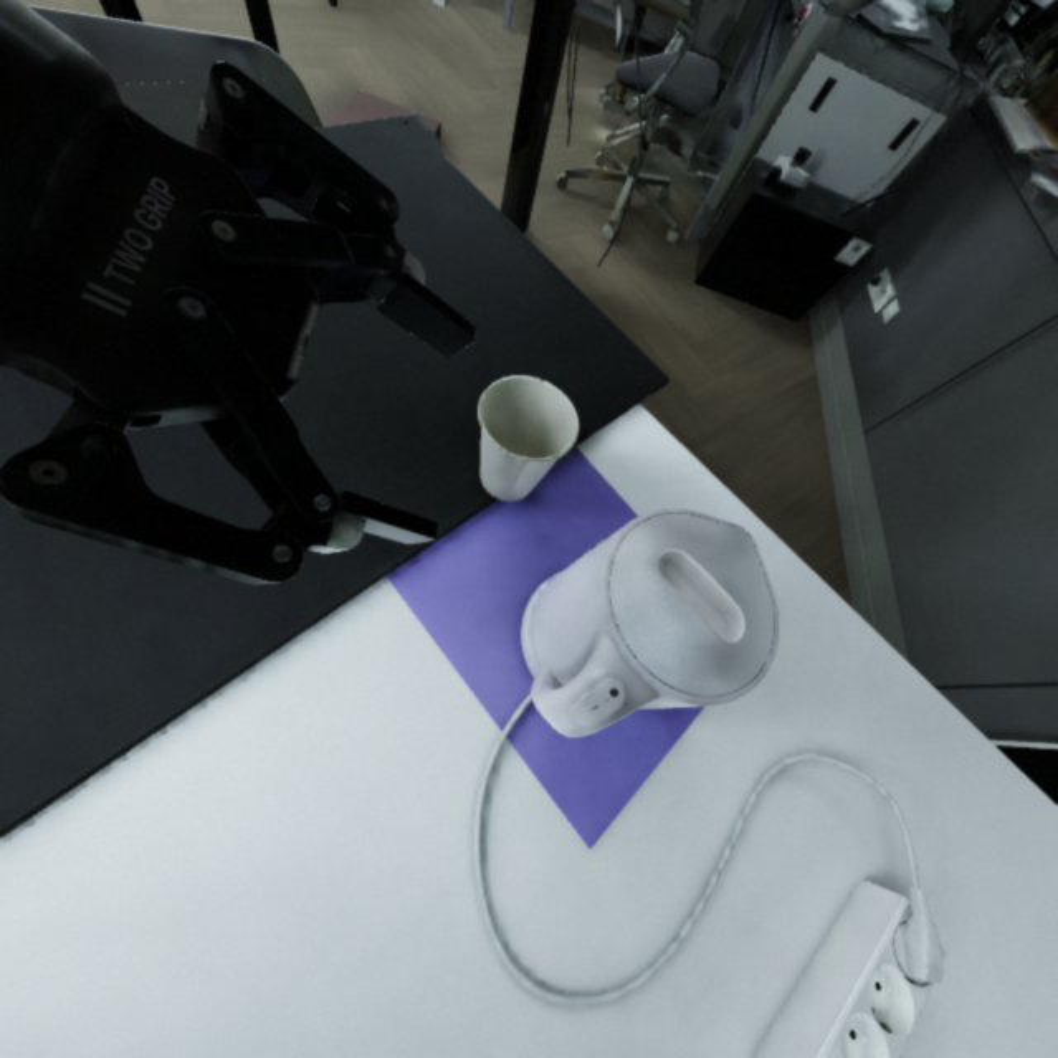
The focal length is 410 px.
[request] gripper aperture needed for the white electric kettle at 640,617?
[reply] ~4.3 in
[request] gripper aperture needed for the white paper cup?
[reply] ~3.3 in
[request] Give me the range from the camera to the white power strip.
[reply] ~12.2 in
[request] What distance is the white power cord from the camera at?
[reply] ~12.4 in
[request] I want the one farther from the camera, the chair at 685,27 or the white paper cup.
[reply] The chair
